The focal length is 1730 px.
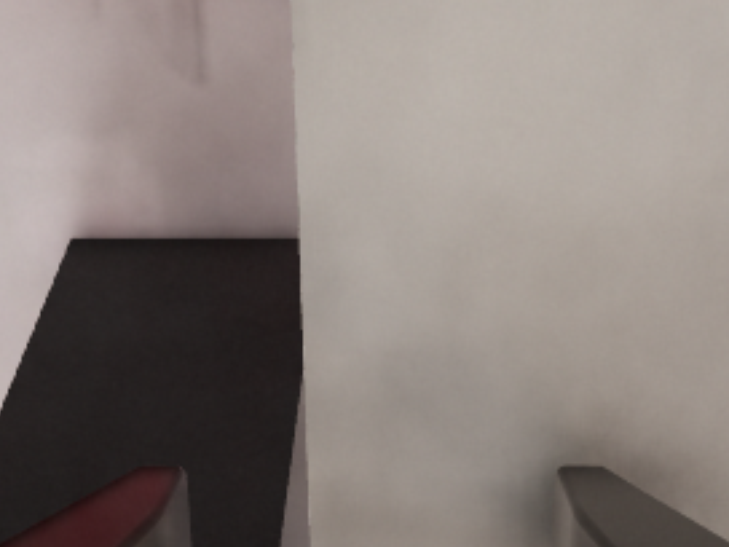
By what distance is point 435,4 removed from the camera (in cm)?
12.4

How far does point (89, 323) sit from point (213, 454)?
0.464 ft

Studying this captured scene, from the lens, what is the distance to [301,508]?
0.83m

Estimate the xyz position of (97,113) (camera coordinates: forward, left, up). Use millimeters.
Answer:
(937, 144, 86)

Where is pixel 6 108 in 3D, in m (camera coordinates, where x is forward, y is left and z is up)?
(0.938, 0.193, 0.089)

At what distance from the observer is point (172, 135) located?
0.94m

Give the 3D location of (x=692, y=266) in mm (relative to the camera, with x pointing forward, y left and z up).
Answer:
(138, -26, 1)

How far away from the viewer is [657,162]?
0.438 feet

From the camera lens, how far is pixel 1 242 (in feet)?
3.21

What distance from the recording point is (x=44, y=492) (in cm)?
75.6

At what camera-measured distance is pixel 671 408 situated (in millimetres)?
145

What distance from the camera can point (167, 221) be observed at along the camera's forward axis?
967 millimetres

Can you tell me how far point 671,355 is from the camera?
14.2 cm

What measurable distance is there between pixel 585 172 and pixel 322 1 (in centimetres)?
2.5
